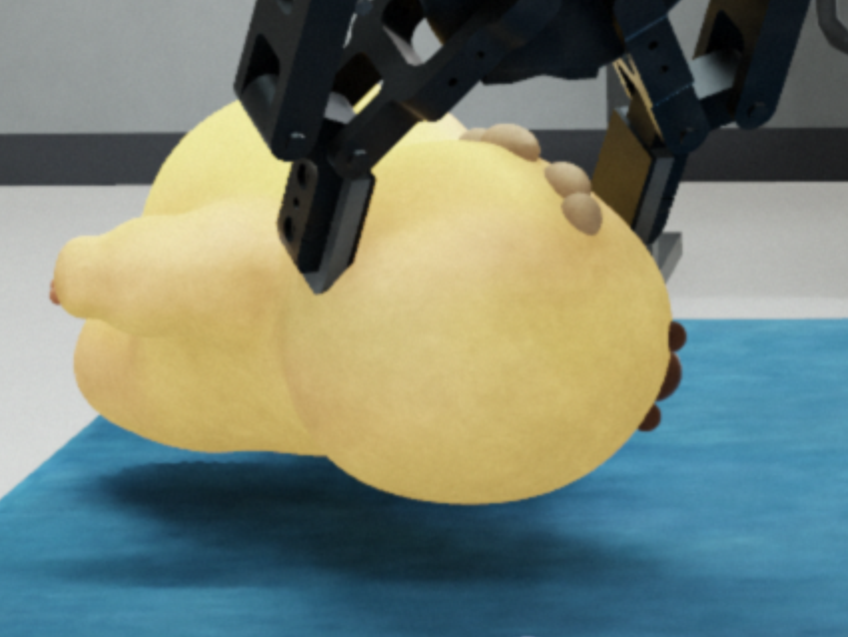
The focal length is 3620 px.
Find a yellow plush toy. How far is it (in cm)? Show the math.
Location: (449, 298)
Opposite edges: (62, 248), (684, 346)
Size in pixels = √((684 - 62)² + (346 - 248)²) = 630 px
True size ≈ 16.5 cm
Depth = focal length · true size / size in pixels = 3620 · 16.5 / 630 = 94.8 cm
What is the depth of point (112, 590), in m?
0.921
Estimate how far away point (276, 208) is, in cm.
93.8
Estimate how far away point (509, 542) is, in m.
0.954
